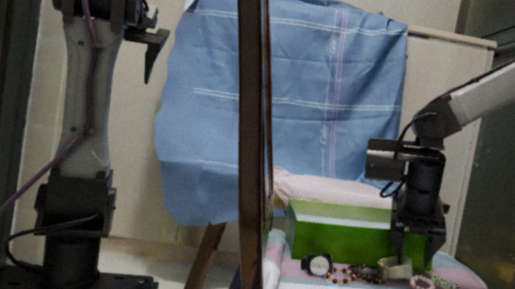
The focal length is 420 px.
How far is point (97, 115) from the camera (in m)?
0.513
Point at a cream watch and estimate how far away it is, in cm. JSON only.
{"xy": [406, 273], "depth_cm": 73.1}
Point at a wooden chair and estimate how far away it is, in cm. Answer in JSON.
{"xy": [259, 207], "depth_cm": 50.6}
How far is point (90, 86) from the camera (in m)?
0.495
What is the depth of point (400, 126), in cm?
176.4
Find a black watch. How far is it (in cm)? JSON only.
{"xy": [318, 264], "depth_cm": 70.1}
